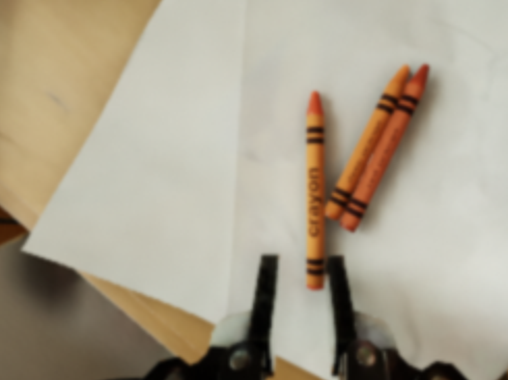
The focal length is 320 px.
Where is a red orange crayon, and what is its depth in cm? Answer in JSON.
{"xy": [380, 160], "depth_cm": 14.2}
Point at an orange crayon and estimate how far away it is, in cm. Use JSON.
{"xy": [318, 200], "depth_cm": 14.4}
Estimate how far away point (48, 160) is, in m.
0.158
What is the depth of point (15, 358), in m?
0.934
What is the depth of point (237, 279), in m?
0.153
